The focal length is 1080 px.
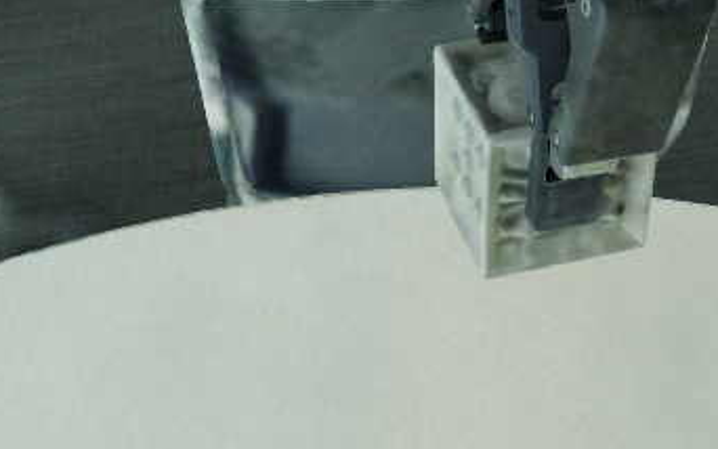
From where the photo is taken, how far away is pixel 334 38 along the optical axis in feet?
2.700

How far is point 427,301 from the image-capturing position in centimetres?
45.8

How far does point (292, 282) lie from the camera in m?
0.473

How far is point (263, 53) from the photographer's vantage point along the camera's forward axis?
0.845 m

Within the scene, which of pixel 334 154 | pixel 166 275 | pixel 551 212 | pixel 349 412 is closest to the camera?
pixel 551 212

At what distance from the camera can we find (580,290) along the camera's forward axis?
455 millimetres

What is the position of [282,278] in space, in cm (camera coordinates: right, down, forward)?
(-3.4, 2.3, 47.6)

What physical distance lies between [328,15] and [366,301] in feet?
1.295

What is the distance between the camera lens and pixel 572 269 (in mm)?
465

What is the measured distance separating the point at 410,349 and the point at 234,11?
0.449 meters

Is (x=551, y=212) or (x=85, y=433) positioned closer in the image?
(x=551, y=212)

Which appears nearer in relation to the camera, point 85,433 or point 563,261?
point 563,261

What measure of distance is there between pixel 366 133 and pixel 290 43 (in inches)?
4.51

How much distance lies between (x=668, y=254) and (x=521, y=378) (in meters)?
0.095

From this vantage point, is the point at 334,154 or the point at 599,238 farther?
the point at 334,154

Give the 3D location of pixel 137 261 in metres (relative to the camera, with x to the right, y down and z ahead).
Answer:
(-0.101, 0.017, 0.492)

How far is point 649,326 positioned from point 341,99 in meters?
0.479

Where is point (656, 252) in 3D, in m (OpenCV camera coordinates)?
(0.129, 0.012, 0.468)

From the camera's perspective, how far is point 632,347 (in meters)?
0.430

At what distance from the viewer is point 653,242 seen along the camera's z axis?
473 millimetres

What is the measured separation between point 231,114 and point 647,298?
1.741 feet

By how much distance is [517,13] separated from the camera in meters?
0.276

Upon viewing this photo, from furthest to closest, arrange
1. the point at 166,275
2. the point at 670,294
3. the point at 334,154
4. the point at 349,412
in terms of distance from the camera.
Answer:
the point at 334,154 → the point at 166,275 → the point at 670,294 → the point at 349,412
